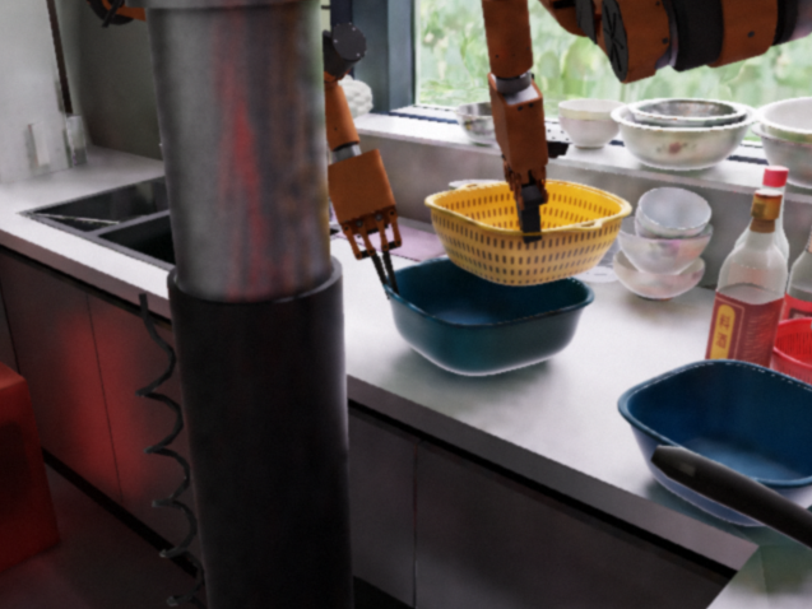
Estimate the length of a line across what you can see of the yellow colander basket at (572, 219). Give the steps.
Actual size ≈ 22.8 cm
Opposite edges: (437, 235), (619, 230)
Size in the image = sqrt((619 - 437)^2 + (235 - 230)^2) = 182 px
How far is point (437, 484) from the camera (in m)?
1.140
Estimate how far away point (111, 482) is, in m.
1.954
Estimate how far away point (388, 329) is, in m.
1.295
